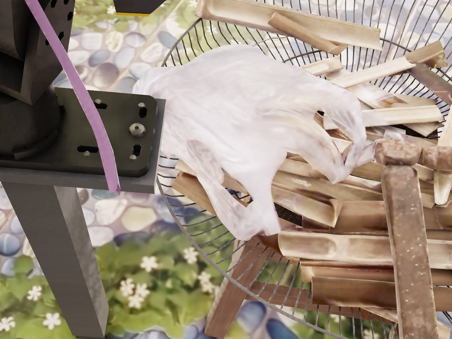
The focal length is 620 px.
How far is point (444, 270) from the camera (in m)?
0.618
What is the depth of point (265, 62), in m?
0.668
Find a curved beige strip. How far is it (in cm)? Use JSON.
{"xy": [291, 196], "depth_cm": 63.2}
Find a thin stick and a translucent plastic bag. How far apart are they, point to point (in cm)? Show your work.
Thin stick: at (285, 26), depth ~ 74.6 cm
Translucent plastic bag: at (215, 108), depth ~ 55.3 cm
Offset across the image ~ 14.2 cm
Depth offset = 74.6 - 55.3 = 19.3 cm
Distance = sqrt(offset across the image**2 + depth offset**2) = sqrt(14.2**2 + 19.3**2) = 24.0 cm
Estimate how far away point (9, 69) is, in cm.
39.4
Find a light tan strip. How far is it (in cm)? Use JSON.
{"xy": [317, 70], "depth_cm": 74.8}
